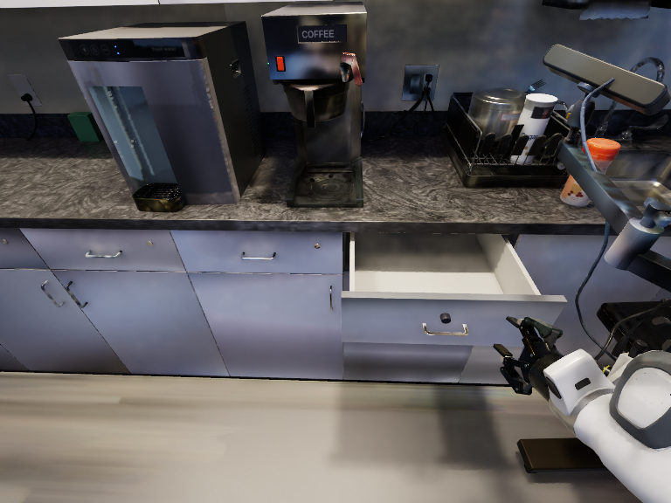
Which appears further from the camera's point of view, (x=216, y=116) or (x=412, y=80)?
(x=412, y=80)

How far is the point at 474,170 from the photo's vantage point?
1.040 metres

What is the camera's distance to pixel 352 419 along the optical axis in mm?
1283

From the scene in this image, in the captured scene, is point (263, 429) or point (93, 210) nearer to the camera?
point (93, 210)

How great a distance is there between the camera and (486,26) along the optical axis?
108.1 centimetres

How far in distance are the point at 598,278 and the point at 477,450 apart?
29.29 inches

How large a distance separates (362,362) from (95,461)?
1.060m

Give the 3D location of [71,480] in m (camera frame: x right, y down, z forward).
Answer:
(-0.947, 0.822, 1.146)

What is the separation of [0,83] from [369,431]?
199.6cm

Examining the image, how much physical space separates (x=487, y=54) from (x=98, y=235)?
1413 millimetres

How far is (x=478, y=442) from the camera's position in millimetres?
1210

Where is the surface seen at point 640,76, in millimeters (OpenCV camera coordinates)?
(383, -220, 401)

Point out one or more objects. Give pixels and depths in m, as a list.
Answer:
- coffee machine (321, 65): 0.679 m
- cupboard (308, 308): 1.115 m
- drawer (91, 247): 0.982 m

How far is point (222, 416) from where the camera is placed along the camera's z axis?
130.5 centimetres

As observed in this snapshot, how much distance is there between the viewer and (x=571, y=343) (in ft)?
3.847

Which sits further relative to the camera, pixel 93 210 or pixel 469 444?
pixel 469 444

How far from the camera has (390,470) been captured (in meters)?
1.148

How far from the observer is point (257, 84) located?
1.227 meters
